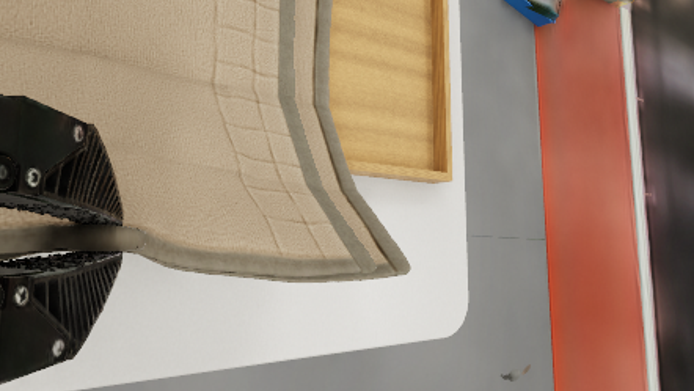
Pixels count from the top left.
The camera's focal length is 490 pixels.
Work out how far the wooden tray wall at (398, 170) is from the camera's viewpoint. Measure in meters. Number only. 0.461
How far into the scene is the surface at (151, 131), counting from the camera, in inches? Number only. 11.4
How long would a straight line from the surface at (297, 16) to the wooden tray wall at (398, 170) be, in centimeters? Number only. 16.4
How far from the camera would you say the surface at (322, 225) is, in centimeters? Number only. 32.7
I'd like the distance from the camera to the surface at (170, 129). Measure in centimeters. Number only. 30.0
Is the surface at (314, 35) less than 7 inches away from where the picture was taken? No
